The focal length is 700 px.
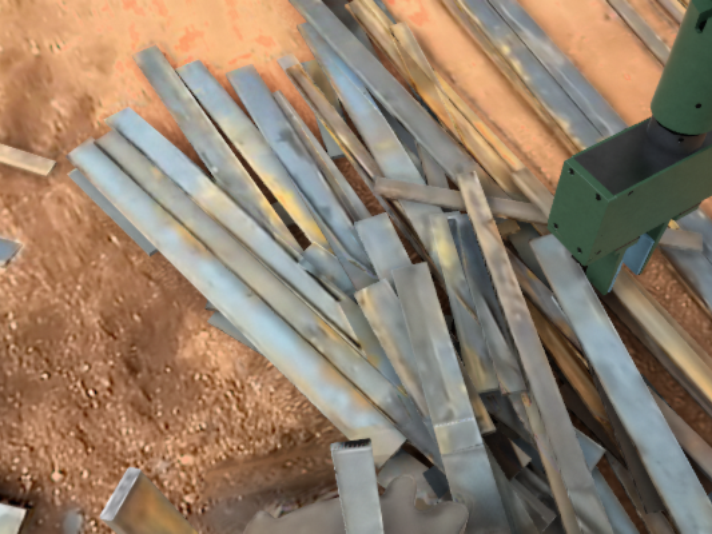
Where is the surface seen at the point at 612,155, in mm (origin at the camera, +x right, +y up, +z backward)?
(167, 73, -450)

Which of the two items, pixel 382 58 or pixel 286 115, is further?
pixel 382 58

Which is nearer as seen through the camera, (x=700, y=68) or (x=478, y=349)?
(x=700, y=68)

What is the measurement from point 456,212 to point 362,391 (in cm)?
19.4

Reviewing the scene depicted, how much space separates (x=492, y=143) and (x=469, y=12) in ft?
0.685

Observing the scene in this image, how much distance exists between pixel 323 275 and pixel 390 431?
15.3cm

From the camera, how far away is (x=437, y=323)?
55.2 centimetres

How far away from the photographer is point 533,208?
2.106 ft

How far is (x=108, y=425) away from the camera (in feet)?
1.939

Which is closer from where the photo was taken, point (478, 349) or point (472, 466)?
point (472, 466)

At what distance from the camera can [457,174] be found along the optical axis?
65.7 centimetres

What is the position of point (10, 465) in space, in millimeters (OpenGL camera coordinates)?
(-280, -161, -576)

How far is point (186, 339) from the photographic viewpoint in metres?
0.634

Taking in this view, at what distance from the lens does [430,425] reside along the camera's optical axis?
0.507 meters

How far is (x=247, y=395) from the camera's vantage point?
60.0 cm

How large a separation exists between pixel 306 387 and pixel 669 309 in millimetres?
326

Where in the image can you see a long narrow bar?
[559, 415]

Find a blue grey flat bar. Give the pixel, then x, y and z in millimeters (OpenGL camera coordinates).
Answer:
[580,298], at (186, -26, -571)

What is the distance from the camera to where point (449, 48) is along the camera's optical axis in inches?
32.03
